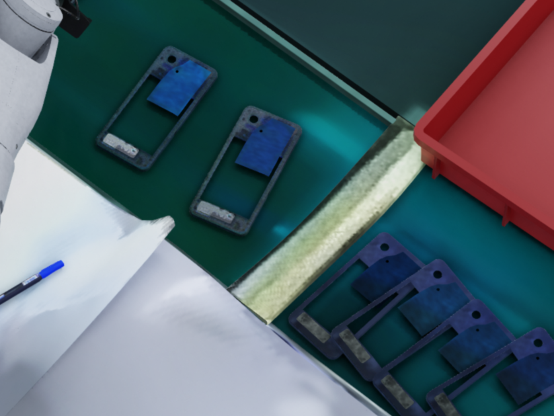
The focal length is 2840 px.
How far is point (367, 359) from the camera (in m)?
3.274
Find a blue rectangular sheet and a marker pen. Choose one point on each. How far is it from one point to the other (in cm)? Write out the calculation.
Blue rectangular sheet: at (270, 144), depth ≈ 342.0 cm
Marker pen: at (20, 288), depth ≈ 330.9 cm
Difference in the image plane ≈ 34.2 cm
Depth difference = 342.0 - 330.9 = 11.1 cm
Straight-line distance = sqrt(difference in the image plane^2 + depth difference^2) = sqrt(34.2^2 + 11.1^2) = 36.0 cm
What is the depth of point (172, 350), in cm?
327.5
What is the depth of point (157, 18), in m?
3.522
